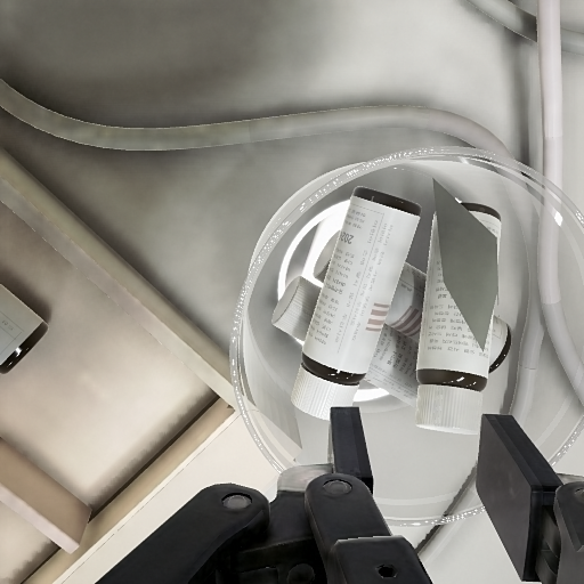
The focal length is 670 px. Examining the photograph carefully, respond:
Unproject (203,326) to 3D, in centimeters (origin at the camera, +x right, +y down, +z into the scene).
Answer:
(-3.5, 1.4, 26.4)

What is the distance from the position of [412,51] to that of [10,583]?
26.7 cm

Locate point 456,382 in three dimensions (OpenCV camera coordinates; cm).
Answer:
(5.3, 2.9, 21.8)

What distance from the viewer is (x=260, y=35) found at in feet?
0.785

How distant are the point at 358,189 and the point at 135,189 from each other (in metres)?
0.085

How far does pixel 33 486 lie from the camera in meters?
0.258

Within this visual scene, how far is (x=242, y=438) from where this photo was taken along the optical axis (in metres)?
0.246

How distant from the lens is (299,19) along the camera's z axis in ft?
0.785

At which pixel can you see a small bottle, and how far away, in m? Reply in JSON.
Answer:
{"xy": [445, 359], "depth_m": 0.219}

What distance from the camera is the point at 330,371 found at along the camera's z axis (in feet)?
0.725

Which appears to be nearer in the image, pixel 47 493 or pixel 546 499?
pixel 546 499

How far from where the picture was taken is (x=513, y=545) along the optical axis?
141 mm

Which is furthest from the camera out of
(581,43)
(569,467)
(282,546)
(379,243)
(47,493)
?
(569,467)

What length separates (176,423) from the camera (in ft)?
0.886

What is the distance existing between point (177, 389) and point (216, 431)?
0.031 metres

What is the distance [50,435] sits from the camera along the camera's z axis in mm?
266

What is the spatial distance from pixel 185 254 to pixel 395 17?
0.380ft

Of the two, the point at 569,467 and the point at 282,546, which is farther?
the point at 569,467
